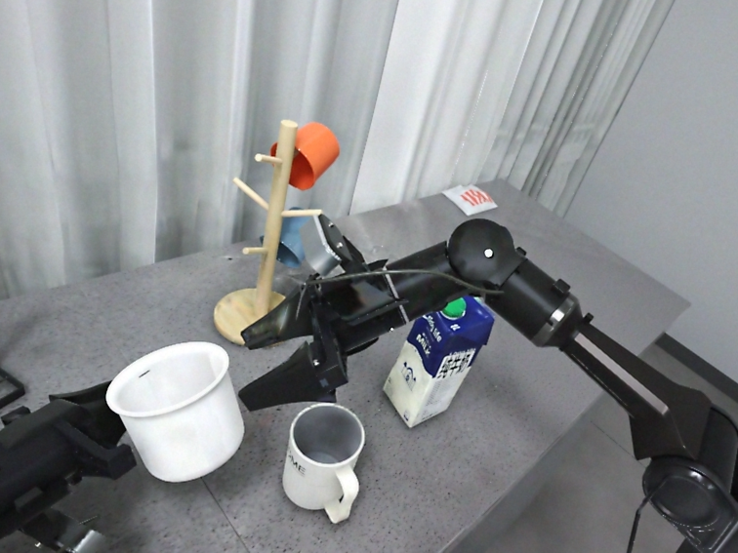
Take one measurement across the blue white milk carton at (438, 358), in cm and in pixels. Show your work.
Real size ≈ 10.1 cm
Edges: (406, 338), (465, 376)
Size in the image = sqrt((465 - 406)^2 + (376 - 338)^2) = 70 px
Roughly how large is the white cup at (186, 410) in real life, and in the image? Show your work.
Real size ≈ 12.2 cm
Edges: (152, 353), (220, 466)
Size in the image = sqrt((220 - 152)^2 + (466 - 353)^2) = 132 px
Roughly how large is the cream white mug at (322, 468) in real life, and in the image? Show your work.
Real size ≈ 12.0 cm
Edges: (316, 509), (332, 404)
Size in the image = sqrt((332 - 316)^2 + (509 - 404)^2) = 106 px
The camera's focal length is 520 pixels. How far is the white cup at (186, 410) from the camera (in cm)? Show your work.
Distance = focal length * real size / size in the image = 520 * 12.2 / 132 = 48.1 cm
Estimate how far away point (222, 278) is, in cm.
87.0
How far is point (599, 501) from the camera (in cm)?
176.3
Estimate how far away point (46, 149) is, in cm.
65.2
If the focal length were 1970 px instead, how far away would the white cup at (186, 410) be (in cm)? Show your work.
Distance = focal length * real size / size in the image = 1970 * 12.2 / 132 = 182.1 cm
